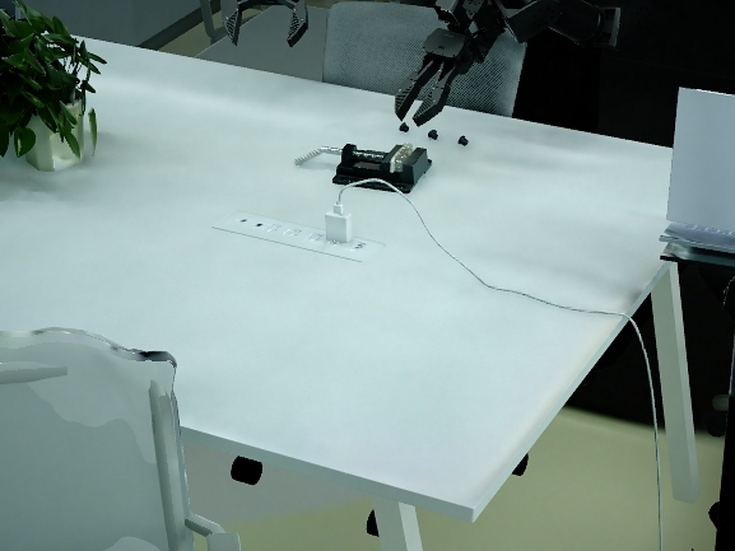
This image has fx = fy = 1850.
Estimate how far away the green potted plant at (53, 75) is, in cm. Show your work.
Real size ≈ 28.7 cm
Opposite edges: (53, 15), (53, 171)
Size in pixels = 171 - 15 = 156 px
Depth = focal length * real size / size in pixels = 1850 * 28.7 / 156 = 340.4 cm
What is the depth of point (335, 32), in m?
3.76
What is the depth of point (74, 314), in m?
2.97
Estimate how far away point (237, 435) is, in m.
2.67
